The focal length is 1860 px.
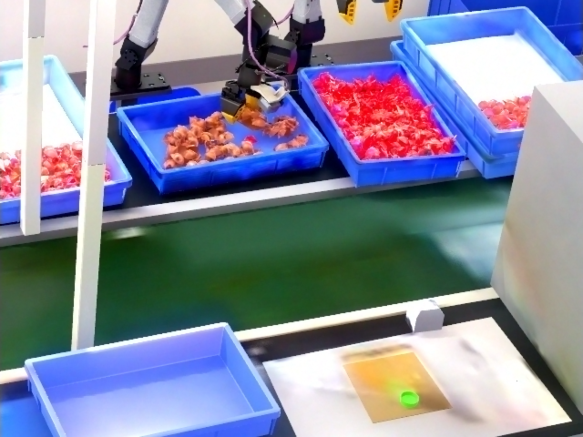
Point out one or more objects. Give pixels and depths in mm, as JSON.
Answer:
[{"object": "blue tray", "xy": [459, 51], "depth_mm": 4824}]

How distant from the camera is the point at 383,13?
20.514 ft

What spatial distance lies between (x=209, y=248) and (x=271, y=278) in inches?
6.56

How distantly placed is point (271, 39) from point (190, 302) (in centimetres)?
74.2

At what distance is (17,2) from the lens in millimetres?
5685

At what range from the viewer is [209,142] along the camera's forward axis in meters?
4.44

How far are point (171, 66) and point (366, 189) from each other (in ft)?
5.82

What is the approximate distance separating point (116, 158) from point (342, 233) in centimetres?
54.6

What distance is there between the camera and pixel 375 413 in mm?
3739

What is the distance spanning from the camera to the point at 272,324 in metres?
3.98

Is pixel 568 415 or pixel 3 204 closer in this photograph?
pixel 568 415

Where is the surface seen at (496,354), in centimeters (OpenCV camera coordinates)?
(43.3, 28.8, 393.8)

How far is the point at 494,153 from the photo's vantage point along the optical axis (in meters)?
4.44

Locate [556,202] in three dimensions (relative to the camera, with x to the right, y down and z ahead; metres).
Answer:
(0.542, -0.033, 3.807)

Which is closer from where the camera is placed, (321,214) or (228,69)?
(321,214)

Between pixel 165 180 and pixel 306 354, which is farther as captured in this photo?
pixel 165 180

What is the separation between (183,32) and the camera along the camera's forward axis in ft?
19.64

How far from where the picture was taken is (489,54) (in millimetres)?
4832
